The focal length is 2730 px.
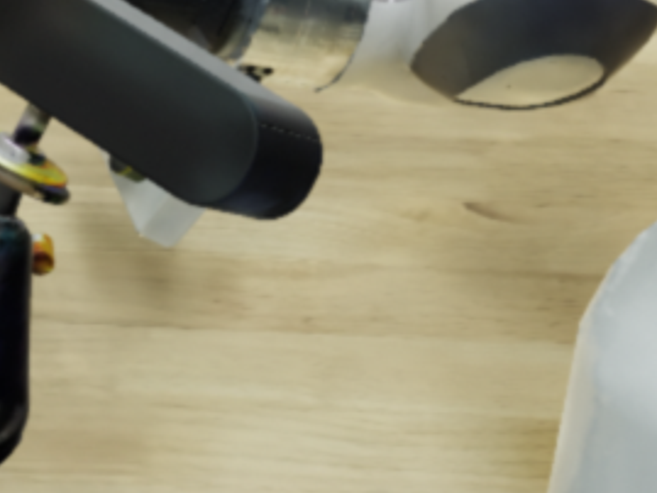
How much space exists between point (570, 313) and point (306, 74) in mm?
173

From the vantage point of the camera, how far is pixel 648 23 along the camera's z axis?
1.077 m

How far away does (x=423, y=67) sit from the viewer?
3.644ft

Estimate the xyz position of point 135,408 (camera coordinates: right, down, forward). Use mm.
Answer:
(-80, 67, 1132)

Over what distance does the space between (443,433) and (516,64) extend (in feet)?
0.536

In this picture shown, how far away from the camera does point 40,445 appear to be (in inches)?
43.66

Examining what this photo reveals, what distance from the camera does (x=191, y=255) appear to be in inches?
48.03

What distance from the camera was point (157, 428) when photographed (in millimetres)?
1124

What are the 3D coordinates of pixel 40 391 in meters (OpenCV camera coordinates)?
(-0.120, 0.061, 1.136)

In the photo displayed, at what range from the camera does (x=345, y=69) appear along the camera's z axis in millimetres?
1128

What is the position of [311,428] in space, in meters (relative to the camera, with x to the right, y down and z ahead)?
(-0.007, 0.075, 1.132)

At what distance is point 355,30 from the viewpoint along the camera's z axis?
3.659 feet

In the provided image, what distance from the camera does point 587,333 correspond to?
1.776ft

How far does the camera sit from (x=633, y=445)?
0.517 m
